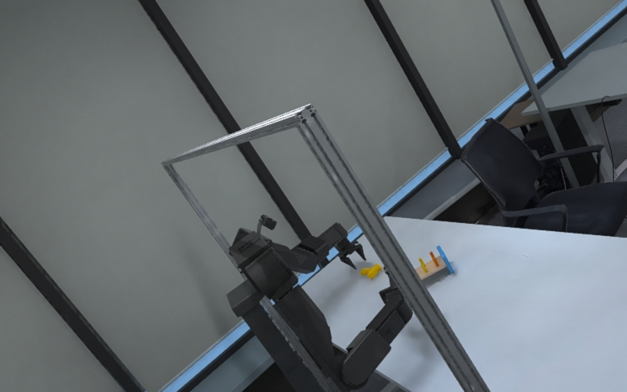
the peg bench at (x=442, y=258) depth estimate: 2.07 m
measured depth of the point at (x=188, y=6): 3.23 m
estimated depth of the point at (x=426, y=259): 2.26 m
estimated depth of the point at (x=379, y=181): 3.80 m
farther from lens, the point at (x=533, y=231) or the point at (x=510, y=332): the point at (x=533, y=231)
